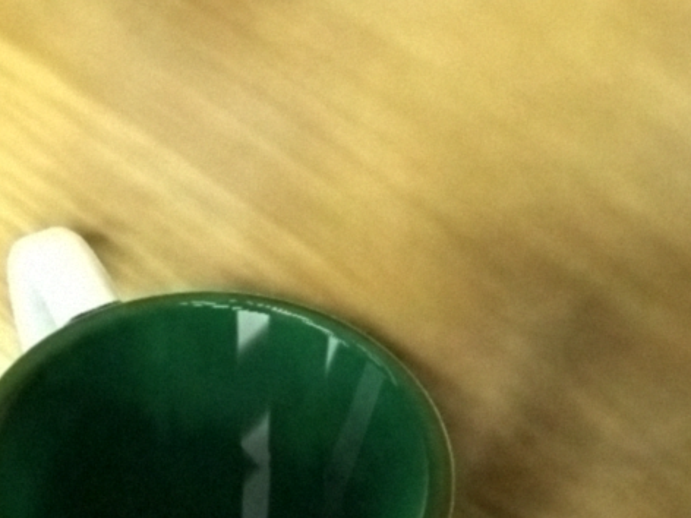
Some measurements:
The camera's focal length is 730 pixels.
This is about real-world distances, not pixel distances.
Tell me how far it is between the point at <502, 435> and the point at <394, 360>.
28 mm.

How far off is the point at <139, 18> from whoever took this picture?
117 mm.

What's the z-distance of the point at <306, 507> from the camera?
154 mm.

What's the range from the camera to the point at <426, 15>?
99 mm.

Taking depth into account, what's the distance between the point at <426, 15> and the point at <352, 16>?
11 mm.

